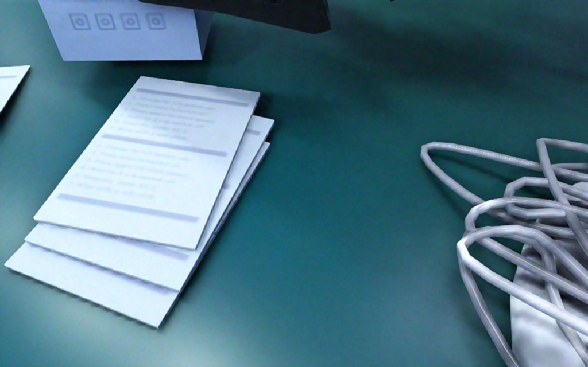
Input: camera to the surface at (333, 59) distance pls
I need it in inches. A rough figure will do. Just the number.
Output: 9
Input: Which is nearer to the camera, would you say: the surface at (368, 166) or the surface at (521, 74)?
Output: surface at (368, 166)
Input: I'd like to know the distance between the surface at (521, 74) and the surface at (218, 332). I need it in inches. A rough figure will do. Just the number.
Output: 8
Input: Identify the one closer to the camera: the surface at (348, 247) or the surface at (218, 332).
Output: surface at (218, 332)
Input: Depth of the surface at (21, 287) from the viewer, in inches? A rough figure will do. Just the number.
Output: 5
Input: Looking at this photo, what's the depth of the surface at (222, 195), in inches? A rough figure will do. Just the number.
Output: 6
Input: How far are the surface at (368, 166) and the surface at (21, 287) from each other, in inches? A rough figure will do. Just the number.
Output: 5
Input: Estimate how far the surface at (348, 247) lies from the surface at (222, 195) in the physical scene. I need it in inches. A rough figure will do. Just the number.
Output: 2
